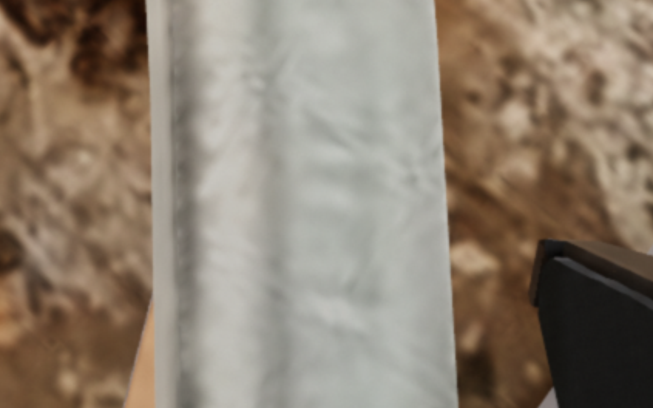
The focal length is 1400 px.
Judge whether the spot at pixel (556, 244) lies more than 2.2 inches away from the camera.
Yes
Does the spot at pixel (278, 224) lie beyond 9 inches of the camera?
No
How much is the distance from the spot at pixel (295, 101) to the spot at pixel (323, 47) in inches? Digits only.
0.2
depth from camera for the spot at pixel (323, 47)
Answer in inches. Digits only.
4.1
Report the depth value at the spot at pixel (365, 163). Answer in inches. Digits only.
4.0
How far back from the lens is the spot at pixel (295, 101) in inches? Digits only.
4.0
